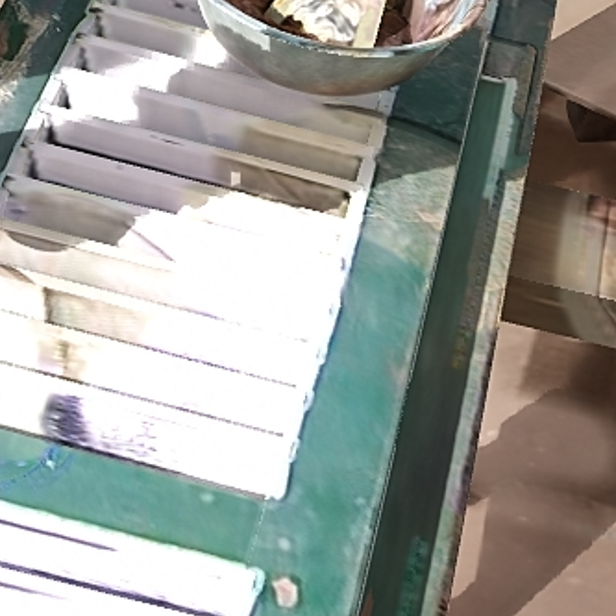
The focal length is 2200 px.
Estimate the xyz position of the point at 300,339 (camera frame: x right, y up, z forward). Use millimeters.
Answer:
(-4, -19, 1320)

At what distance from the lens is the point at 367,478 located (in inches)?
48.21

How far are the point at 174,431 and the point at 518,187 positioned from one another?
40.4 cm

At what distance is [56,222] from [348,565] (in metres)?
0.317

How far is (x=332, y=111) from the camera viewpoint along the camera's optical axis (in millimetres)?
1481

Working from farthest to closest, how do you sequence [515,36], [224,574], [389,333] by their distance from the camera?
[515,36] → [389,333] → [224,574]

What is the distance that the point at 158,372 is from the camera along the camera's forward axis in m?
1.258

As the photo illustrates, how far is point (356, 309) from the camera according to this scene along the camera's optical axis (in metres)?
1.331

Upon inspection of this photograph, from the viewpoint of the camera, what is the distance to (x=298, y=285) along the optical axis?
1.354 metres

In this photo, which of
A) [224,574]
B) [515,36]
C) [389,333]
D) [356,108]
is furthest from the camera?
[515,36]

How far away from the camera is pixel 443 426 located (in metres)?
1.329

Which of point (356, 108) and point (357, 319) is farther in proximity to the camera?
point (356, 108)

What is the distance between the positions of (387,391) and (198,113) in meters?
0.272

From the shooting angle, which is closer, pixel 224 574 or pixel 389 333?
pixel 224 574

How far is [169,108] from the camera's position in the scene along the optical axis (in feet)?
4.759

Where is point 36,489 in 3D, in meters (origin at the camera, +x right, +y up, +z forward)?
(-0.145, -0.097, 1.171)

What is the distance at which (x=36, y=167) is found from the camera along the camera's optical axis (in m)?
1.385

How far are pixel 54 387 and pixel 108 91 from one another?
0.292 meters

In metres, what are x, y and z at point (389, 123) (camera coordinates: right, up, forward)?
(0.055, 0.125, 1.484)

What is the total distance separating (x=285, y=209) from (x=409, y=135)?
0.133m

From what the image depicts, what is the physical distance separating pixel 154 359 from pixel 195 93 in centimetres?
28.2

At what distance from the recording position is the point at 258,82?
1488mm
